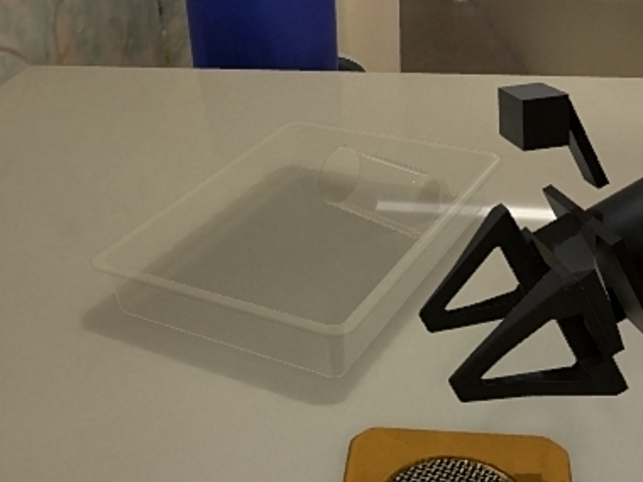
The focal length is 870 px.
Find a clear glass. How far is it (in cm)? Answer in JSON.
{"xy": [347, 166], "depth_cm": 83.6}
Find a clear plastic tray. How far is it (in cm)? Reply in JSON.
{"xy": [246, 249], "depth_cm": 83.0}
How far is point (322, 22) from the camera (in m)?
1.49
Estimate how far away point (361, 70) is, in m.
1.63
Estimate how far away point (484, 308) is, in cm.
50.0
